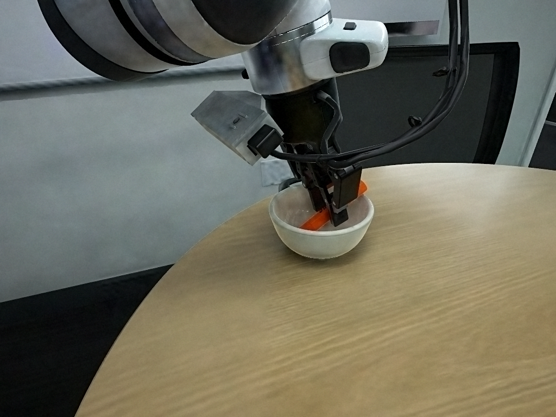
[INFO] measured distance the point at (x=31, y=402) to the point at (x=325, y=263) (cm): 116
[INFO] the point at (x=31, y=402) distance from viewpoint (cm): 101
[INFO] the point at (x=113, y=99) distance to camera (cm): 104
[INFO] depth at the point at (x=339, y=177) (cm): 31
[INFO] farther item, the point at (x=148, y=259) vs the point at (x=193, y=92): point at (x=148, y=259)
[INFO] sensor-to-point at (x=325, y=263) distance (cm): 41
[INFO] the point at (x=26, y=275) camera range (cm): 122
